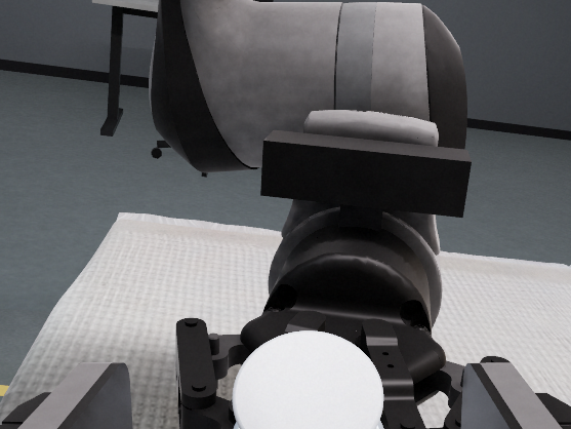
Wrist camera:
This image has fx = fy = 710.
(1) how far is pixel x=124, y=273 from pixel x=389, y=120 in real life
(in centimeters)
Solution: 41.5 centimeters
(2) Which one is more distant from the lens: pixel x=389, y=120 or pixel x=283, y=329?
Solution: pixel x=389, y=120
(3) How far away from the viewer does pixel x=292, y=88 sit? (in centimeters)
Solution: 37.9 centimeters
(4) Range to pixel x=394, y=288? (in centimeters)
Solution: 29.7 centimeters
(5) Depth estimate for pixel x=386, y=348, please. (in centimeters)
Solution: 26.3 centimeters
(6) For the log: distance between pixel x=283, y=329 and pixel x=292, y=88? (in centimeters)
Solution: 14.7 centimeters
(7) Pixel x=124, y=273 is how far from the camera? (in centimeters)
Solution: 67.9 centimeters
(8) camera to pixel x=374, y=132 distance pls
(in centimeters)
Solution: 33.0 centimeters
